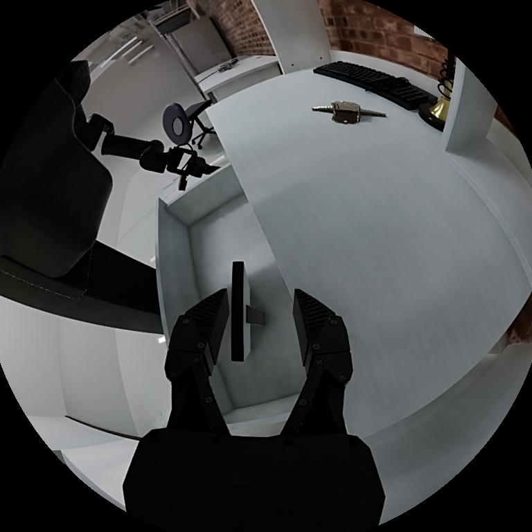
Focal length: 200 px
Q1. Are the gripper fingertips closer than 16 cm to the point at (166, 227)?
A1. no

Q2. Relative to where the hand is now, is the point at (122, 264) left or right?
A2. left

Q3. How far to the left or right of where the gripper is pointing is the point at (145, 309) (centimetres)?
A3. left by 30 cm

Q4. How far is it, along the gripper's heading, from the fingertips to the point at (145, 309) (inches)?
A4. about 7 in

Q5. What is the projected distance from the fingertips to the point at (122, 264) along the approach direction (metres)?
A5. about 0.22 m

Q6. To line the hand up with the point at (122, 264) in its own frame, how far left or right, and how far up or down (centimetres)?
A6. left by 35 cm; down by 5 cm

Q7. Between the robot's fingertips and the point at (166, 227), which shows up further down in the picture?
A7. the robot's fingertips

